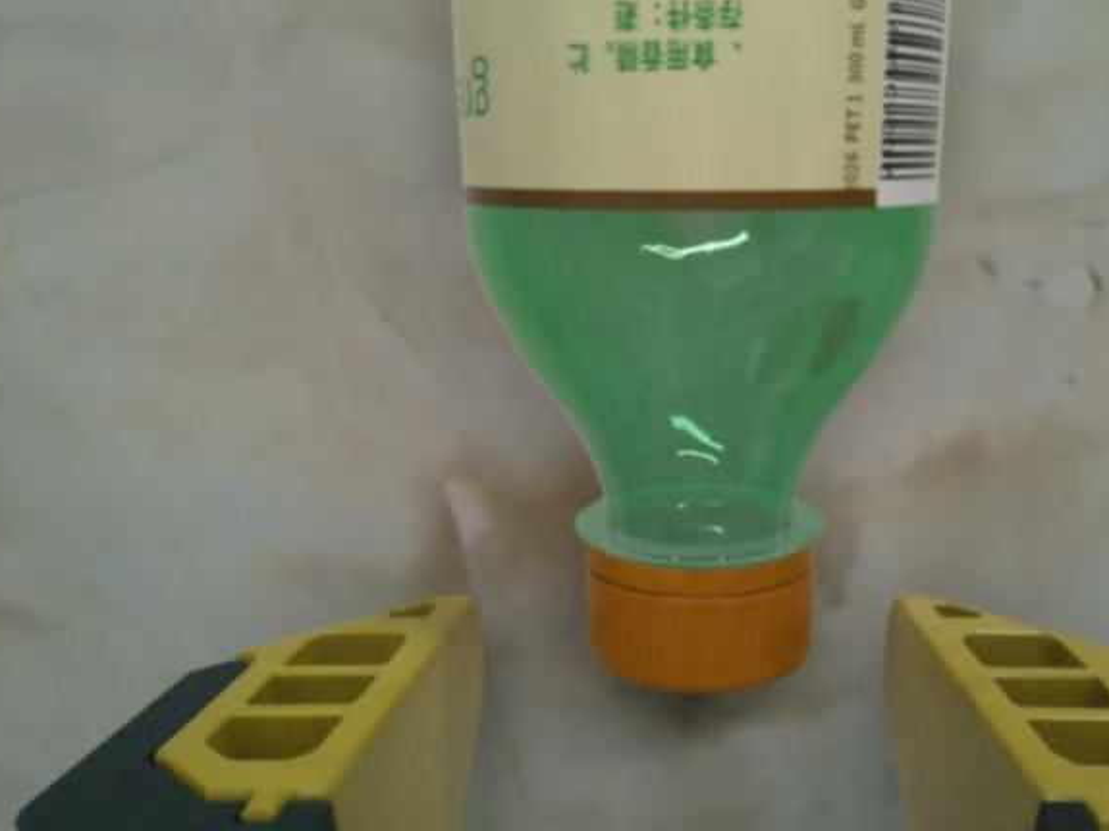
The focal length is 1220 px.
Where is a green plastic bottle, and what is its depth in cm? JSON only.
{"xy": [714, 278], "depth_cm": 12.7}
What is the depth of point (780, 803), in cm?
19.5
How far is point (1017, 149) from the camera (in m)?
0.180
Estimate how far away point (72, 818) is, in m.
0.100
